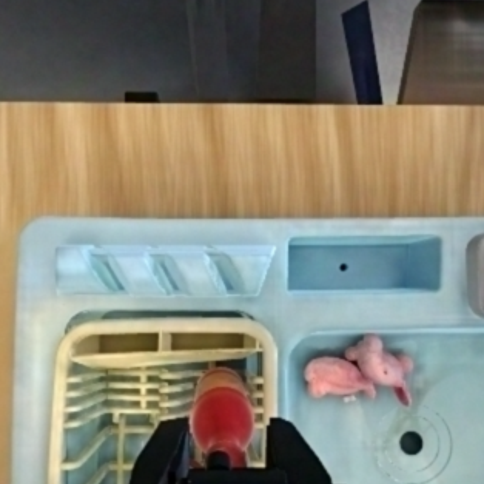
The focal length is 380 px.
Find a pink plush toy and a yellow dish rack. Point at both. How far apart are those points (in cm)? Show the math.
Pink plush toy: pixel (319, 376), depth ~ 26.9 cm
Yellow dish rack: pixel (145, 339), depth ~ 25.9 cm
Difference across the image ~ 12.6 cm
Depth difference = 26.9 - 25.9 = 1.0 cm
Straight-line distance = sqrt(difference across the image**2 + depth difference**2) = sqrt(12.6**2 + 1.0**2) = 12.6 cm
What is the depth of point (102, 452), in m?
0.276
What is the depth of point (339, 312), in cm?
22.8
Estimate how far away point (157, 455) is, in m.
0.137
